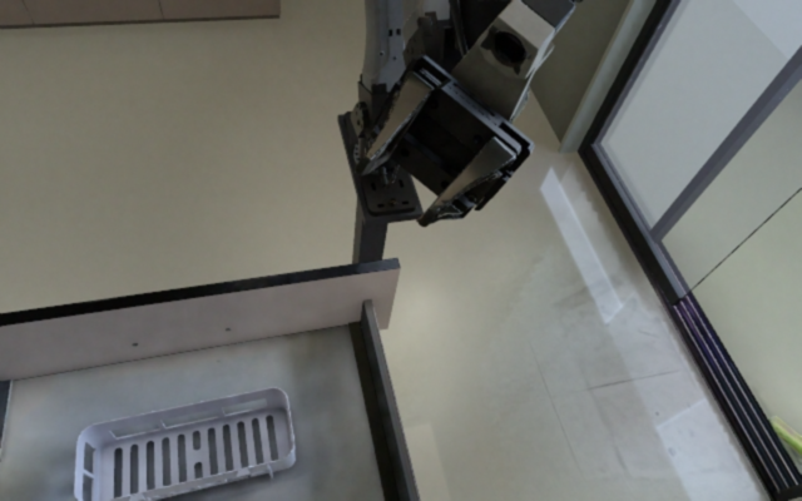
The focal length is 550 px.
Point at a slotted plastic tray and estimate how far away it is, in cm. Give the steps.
Location: (104, 450)
Endpoints: (174, 407), (188, 492)
Apparent size = √((188 - 174)² + (492 - 407)²) = 86 px
True size ≈ 11.3 cm
Distance from the camera = focal length · true size / apparent size = 550 · 11.3 / 86 = 72.3 cm
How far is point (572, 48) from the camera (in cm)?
198.1
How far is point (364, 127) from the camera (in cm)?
70.1
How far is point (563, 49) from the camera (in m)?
2.037
